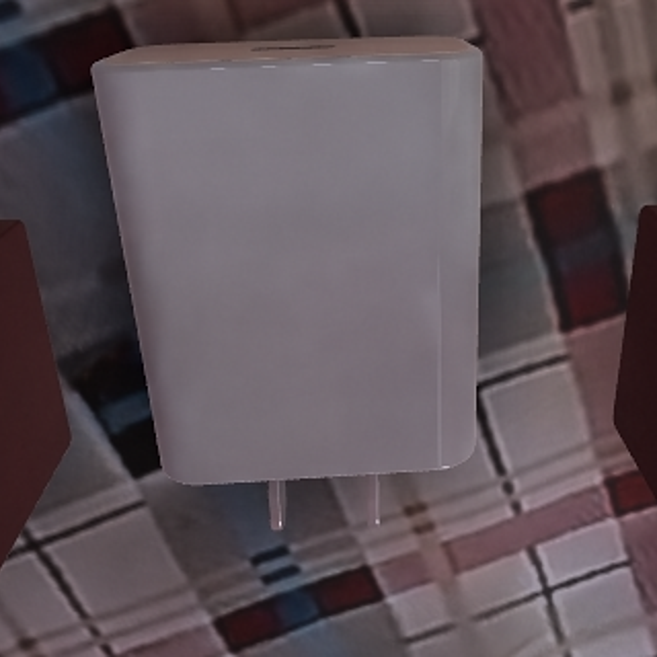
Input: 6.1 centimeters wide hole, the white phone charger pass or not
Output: Yes
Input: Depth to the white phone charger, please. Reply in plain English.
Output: In this image, the depth of the white phone charger is roughly 7.6 centimeters.
